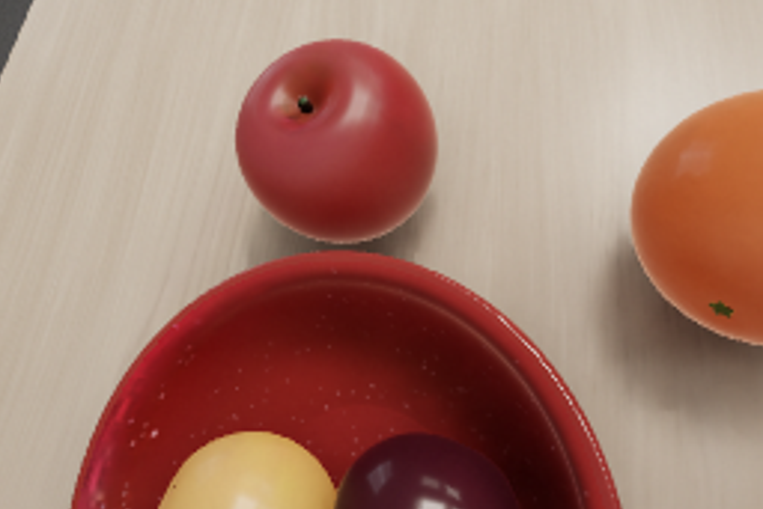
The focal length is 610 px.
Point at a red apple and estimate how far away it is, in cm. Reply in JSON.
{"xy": [341, 153], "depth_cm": 19.7}
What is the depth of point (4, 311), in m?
0.318
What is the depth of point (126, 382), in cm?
20.9
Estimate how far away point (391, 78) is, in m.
0.206
